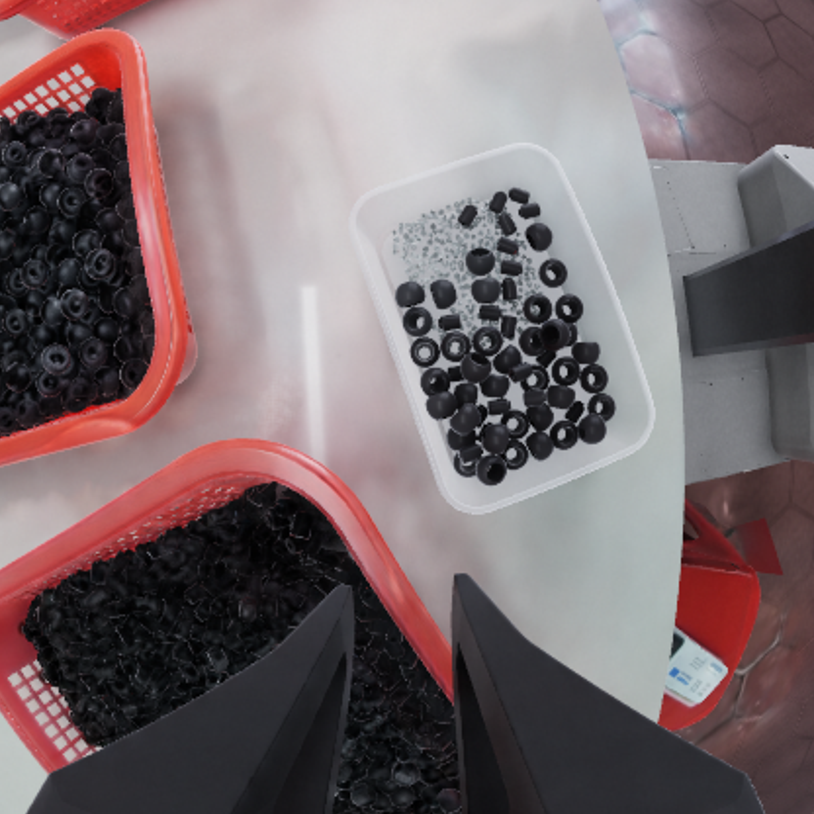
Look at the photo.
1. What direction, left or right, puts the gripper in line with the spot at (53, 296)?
left
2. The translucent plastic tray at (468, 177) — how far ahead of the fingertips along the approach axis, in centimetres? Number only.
20.9
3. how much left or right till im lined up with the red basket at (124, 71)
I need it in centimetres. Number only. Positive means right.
-16.2
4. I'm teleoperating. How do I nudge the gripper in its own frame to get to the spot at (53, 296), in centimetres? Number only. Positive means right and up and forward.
(-21.6, 4.0, 17.0)
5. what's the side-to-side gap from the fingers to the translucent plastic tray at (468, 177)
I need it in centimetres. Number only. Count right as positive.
3.4
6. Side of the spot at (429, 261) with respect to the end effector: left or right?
right
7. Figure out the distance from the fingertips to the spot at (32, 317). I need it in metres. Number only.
0.286
